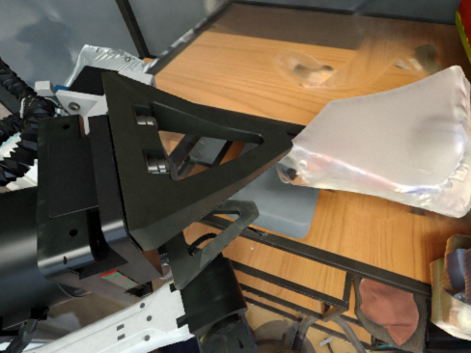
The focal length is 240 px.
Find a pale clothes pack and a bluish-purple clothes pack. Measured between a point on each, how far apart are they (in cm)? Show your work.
Pale clothes pack: at (350, 145), depth: about 19.0 cm
Bluish-purple clothes pack: at (455, 261), depth: about 37.3 cm
Offset in the image plane: about 28.4 cm
Depth offset = 37.3 - 19.0 = 18.3 cm
Straight-line distance = sqrt(offset in the image plane^2 + depth offset^2) = sqrt(28.4^2 + 18.3^2) = 33.8 cm
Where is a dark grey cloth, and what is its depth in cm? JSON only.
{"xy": [372, 328], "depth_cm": 72.5}
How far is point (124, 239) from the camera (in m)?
0.065
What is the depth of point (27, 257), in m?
0.089
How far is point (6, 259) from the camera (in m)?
0.087
